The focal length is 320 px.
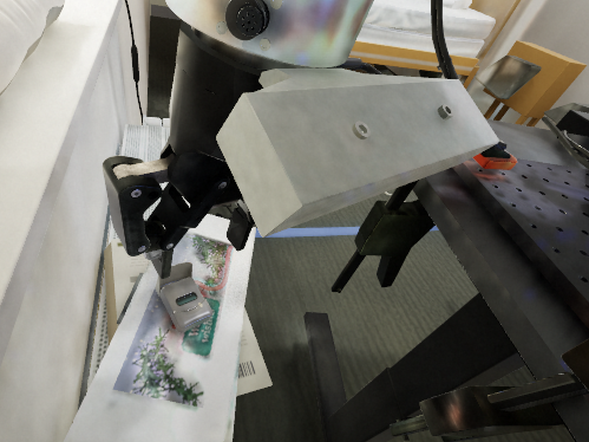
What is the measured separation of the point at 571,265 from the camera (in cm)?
25.0

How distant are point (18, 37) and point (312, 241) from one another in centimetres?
114.2

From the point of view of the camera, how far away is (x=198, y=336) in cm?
31.8

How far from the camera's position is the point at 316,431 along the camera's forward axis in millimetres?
806

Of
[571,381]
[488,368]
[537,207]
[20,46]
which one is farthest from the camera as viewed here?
[488,368]

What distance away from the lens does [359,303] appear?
3.776 feet

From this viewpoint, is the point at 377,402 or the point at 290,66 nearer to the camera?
the point at 290,66

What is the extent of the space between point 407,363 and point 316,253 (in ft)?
2.52

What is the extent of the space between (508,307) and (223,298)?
262mm

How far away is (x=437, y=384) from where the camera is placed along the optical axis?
17.89 inches

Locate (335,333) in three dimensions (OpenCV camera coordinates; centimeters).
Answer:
(12.4, 36.4, 103.2)

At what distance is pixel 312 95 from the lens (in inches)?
3.87

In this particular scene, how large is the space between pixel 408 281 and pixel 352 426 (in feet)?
2.46

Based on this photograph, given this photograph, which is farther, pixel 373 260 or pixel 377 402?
pixel 373 260

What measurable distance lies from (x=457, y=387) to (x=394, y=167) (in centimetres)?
43.0

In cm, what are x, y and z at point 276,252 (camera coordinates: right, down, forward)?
(-7.7, 12.3, 121.8)

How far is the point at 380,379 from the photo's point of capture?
1.881 feet

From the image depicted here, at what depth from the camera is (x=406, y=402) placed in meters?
0.51

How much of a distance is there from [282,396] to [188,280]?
0.65 meters

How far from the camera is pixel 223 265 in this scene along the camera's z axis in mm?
395

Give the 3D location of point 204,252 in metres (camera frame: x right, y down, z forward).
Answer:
(-0.118, 0.041, 0.397)

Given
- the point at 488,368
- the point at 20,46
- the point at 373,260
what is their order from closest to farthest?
the point at 20,46
the point at 488,368
the point at 373,260
